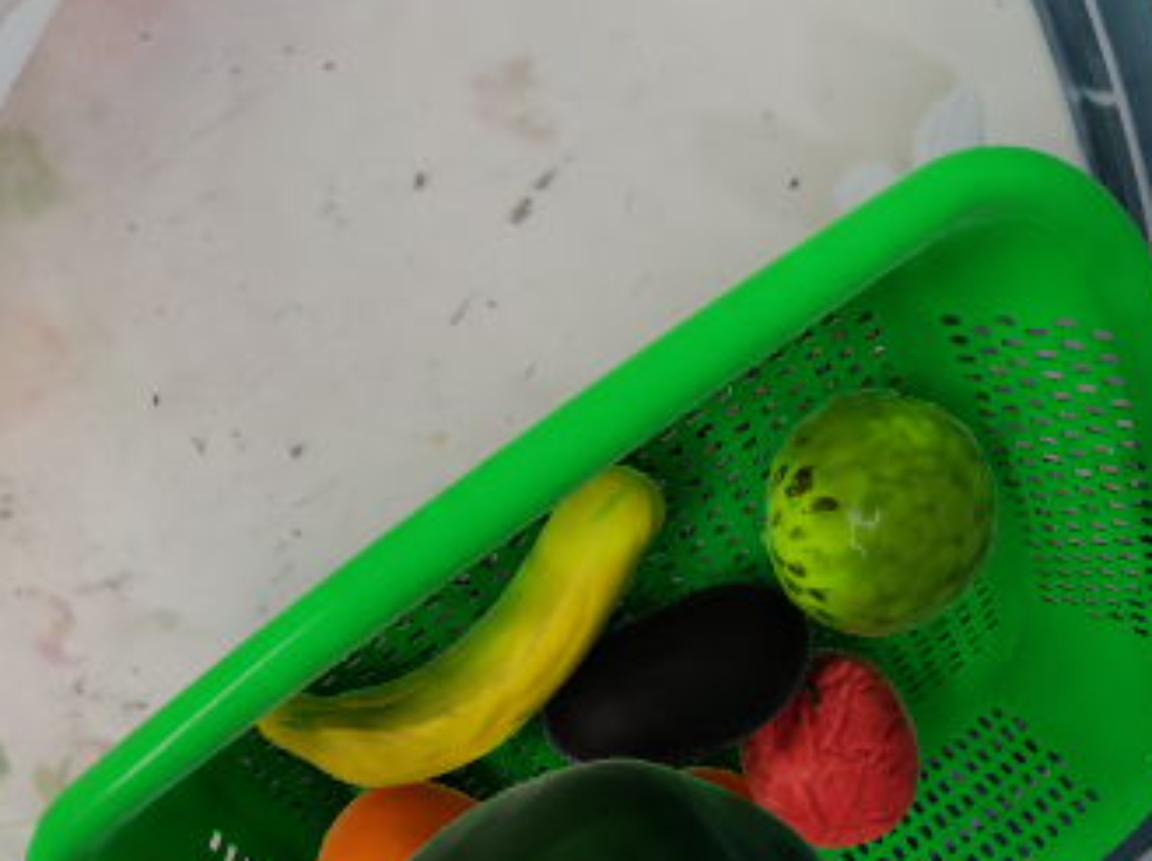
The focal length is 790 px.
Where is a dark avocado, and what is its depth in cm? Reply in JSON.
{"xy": [646, 687], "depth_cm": 23.1}
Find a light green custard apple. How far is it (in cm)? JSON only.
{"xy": [870, 551], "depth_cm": 20.8}
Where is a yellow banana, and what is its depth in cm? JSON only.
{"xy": [390, 736], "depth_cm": 23.6}
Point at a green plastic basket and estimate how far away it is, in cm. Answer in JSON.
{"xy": [134, 855], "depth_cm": 20.5}
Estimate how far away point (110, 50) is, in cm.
17.6
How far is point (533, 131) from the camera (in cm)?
21.5
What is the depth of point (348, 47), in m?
0.194
